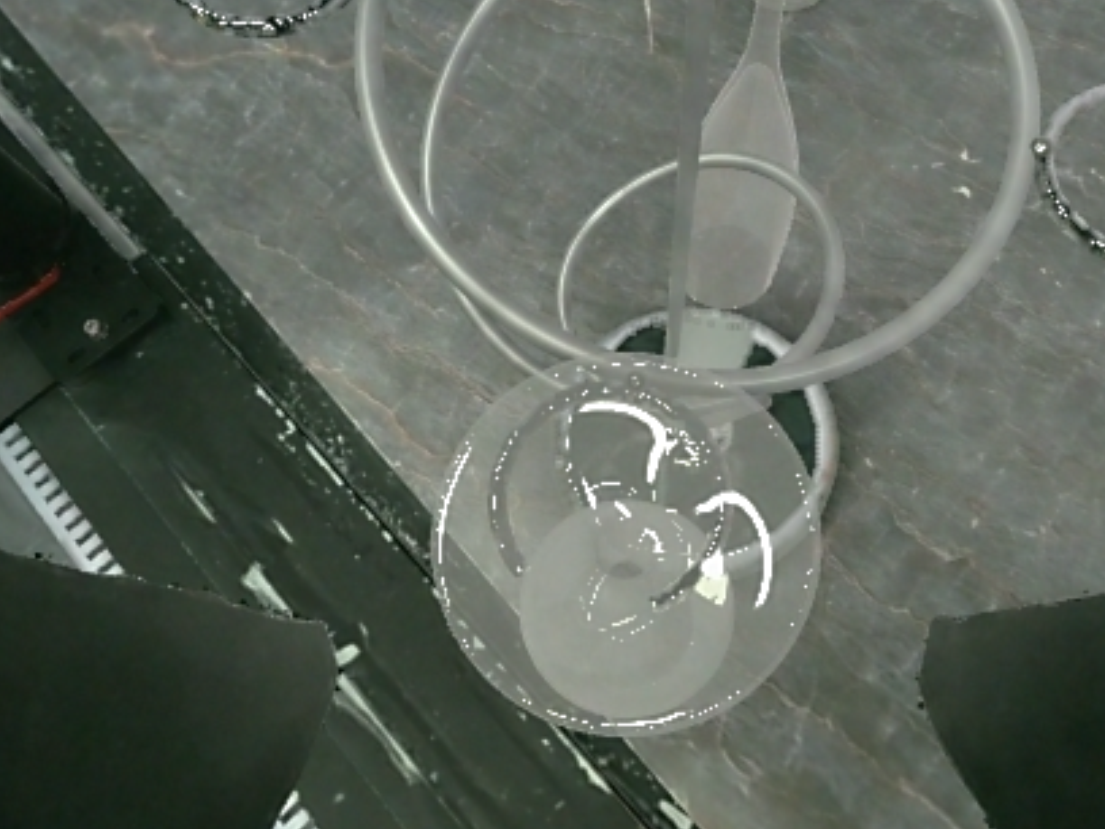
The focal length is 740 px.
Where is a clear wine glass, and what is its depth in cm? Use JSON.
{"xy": [621, 502], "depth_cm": 13.9}
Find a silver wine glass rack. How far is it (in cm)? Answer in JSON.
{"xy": [716, 342], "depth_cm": 38.2}
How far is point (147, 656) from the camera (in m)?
0.067
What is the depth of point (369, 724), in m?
0.359
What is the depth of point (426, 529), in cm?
40.2
